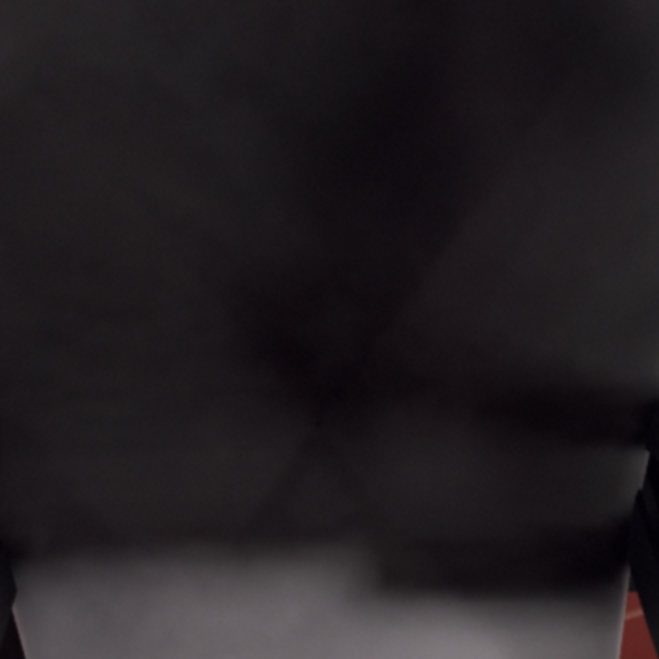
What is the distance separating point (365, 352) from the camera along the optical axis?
3.16 inches

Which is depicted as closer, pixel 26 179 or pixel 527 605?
pixel 26 179

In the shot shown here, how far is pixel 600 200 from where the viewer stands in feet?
0.238

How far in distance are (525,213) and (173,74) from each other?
0.042 metres

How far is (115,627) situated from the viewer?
98mm

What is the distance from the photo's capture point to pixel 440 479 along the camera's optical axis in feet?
0.290

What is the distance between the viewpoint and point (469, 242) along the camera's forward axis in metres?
0.074

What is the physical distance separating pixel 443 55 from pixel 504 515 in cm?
6.1

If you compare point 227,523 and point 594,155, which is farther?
point 227,523

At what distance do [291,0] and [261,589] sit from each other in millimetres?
77

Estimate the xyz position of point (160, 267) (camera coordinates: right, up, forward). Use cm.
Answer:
(-2.0, 0.7, 7.5)

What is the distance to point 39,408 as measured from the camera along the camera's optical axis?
0.267 feet

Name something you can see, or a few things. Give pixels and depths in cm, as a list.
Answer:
- rectangular slab (442,202): 7.3 cm

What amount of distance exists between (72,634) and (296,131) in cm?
7.9

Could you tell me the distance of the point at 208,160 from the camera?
7.0 centimetres

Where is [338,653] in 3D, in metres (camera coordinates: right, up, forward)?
(0.001, -0.048, 0.101)

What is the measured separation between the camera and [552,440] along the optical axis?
8.7cm
